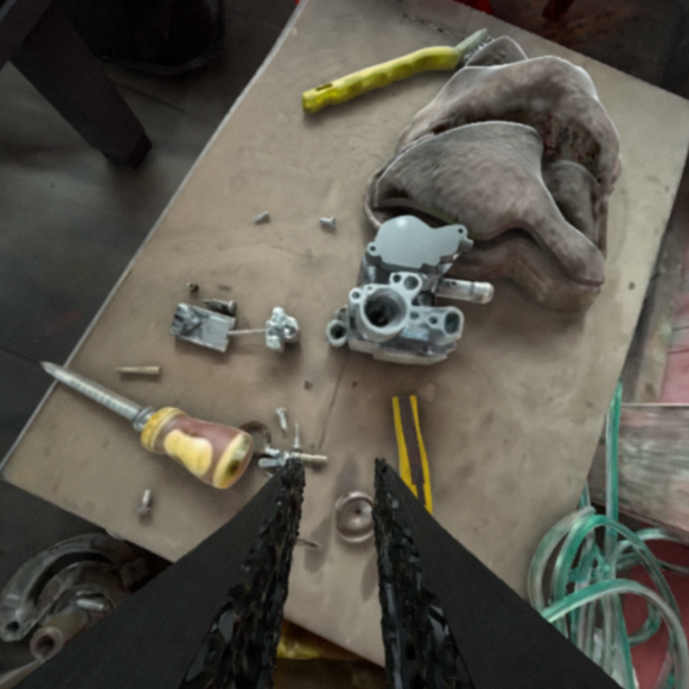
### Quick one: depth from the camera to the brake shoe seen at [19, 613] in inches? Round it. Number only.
9

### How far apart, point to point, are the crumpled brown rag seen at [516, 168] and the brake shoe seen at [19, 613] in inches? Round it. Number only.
19

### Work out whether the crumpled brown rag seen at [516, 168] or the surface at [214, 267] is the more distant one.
surface at [214, 267]

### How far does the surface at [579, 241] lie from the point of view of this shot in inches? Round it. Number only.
7

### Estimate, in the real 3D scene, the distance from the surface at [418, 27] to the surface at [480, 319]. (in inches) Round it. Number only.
10

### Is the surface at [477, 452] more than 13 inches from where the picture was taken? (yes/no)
no

